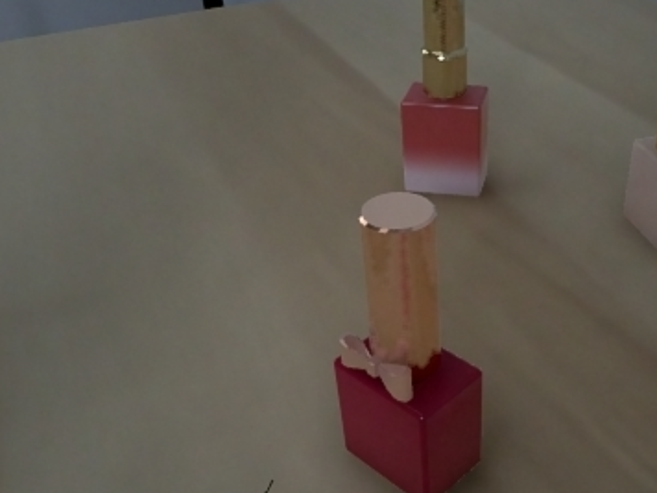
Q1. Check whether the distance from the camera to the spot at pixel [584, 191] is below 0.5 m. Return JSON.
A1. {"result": true}

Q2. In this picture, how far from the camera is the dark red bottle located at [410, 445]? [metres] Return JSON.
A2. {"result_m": 0.176}

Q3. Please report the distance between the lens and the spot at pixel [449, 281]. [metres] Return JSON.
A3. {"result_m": 0.266}

